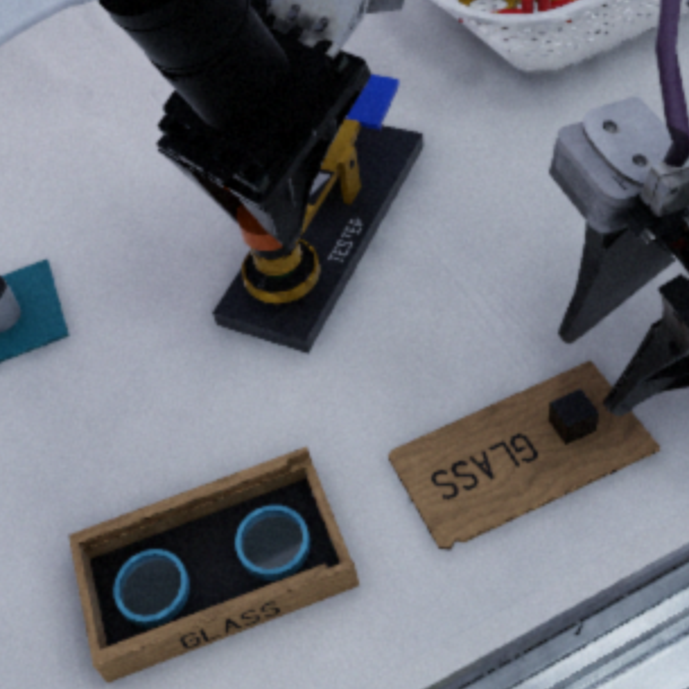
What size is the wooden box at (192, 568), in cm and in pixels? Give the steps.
Real size ≈ 14.0 cm
Opposite edges: (83, 610), (334, 514)
Apparent size = √((334 - 83)² + (610 - 514)²) = 269 px
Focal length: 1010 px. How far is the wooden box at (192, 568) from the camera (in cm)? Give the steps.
Depth = focal length × real size / apparent size = 1010 × 14.0 / 269 = 52.6 cm
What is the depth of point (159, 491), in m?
0.59
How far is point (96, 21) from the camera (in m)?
0.93
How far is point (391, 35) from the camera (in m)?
0.85
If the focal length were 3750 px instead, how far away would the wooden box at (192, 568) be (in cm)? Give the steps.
Depth = focal length × real size / apparent size = 3750 × 14.0 / 269 = 195.2 cm
